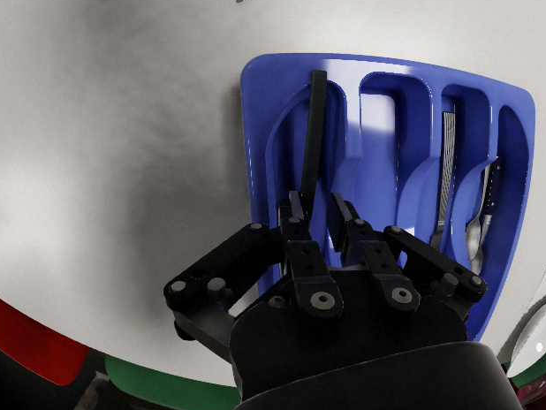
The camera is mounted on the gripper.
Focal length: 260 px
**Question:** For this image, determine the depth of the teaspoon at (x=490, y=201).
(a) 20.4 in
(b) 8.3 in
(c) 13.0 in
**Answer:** b

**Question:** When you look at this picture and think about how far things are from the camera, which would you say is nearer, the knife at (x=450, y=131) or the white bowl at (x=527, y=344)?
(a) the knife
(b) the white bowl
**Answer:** a

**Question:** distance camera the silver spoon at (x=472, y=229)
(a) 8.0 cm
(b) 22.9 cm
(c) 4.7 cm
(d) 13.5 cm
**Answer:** b

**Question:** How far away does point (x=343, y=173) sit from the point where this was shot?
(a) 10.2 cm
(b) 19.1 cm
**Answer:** b

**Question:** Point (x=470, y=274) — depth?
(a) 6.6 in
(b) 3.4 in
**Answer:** b

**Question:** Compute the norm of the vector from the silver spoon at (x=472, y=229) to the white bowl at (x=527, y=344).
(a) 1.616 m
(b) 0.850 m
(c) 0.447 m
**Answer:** c

